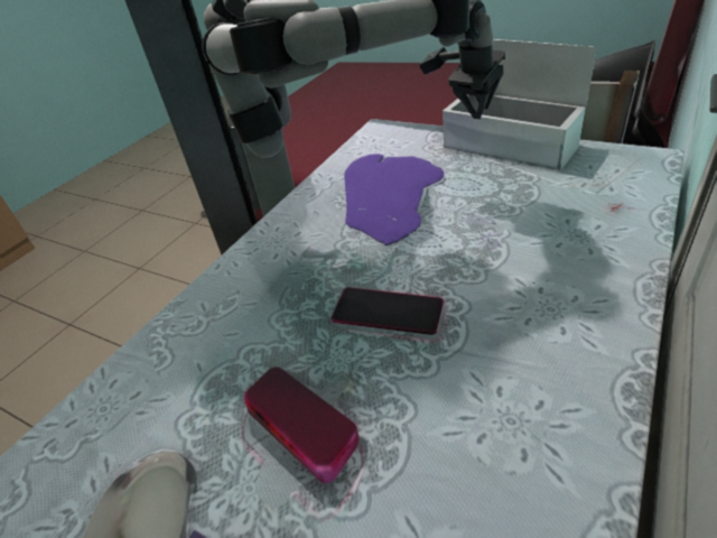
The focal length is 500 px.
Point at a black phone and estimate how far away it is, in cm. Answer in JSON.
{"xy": [400, 316], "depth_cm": 77.5}
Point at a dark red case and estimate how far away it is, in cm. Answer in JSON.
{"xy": [319, 454], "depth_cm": 58.3}
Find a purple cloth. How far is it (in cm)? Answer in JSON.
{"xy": [396, 214], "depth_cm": 100.0}
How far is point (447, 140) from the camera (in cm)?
119.5
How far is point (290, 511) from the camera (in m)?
0.571
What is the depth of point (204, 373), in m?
0.748
